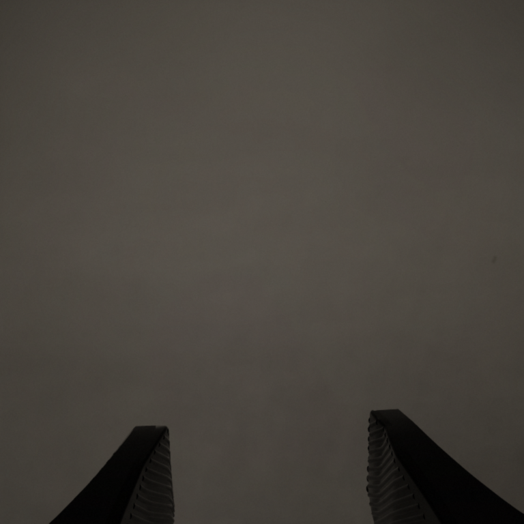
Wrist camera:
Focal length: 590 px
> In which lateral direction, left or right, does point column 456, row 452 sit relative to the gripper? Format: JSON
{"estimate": "right"}
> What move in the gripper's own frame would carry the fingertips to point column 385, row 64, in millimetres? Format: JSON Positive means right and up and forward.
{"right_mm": 80, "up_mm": 77, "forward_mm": 269}
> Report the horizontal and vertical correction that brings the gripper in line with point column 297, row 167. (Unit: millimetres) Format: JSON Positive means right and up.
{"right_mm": 24, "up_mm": 22}
